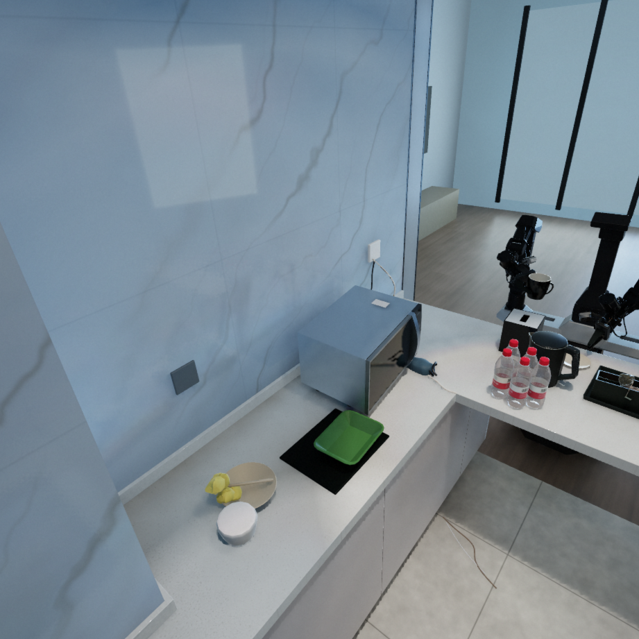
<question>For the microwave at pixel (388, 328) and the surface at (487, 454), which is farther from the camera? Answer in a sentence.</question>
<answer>That's the surface at (487, 454).</answer>
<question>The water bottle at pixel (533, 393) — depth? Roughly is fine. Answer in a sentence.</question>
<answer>That's 1.5 m.</answer>
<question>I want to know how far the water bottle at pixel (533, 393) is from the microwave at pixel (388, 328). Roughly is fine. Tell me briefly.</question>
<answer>approx 0.6 m</answer>
